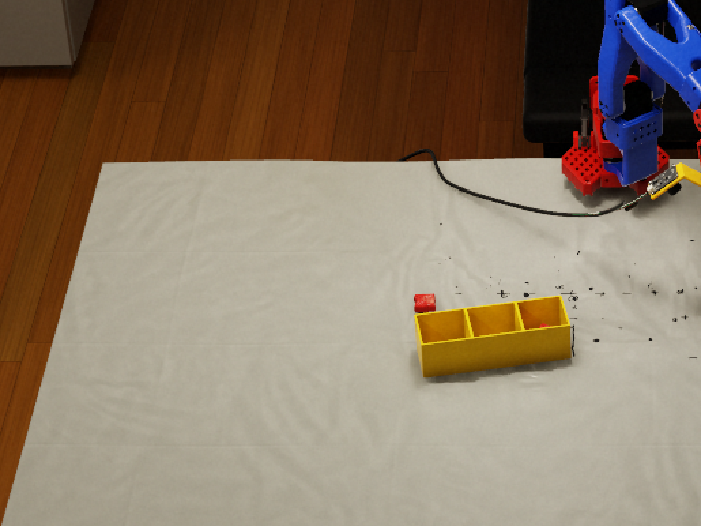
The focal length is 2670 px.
I'm wondering how far the yellow box at (441, 341) is from the point at (308, 449).
[A] 0.09 m
[B] 0.05 m
[C] 0.17 m
[D] 0.03 m
Answer: [C] 0.17 m
Camera-to-yellow box at (441, 341) range?
[A] 2.52 m
[B] 4.21 m
Answer: [A] 2.52 m
What depth does the camera see the point at (199, 513) at?
[A] 3.55 m
[B] 1.11 m
[C] 2.41 m
[D] 1.63 m
Answer: [C] 2.41 m
How far is the point at (308, 449) from me, looking through this camera?
[A] 2.47 m
[B] 5.01 m
[C] 3.52 m
[D] 7.15 m
Answer: [A] 2.47 m
Is the point at (532, 243) at less than 2 m from the camera?
[A] Yes
[B] No
Answer: [B] No
i need the depth for the point at (519, 338)
[A] 6.70 m
[B] 4.11 m
[C] 2.52 m
[D] 1.55 m
Answer: [C] 2.52 m
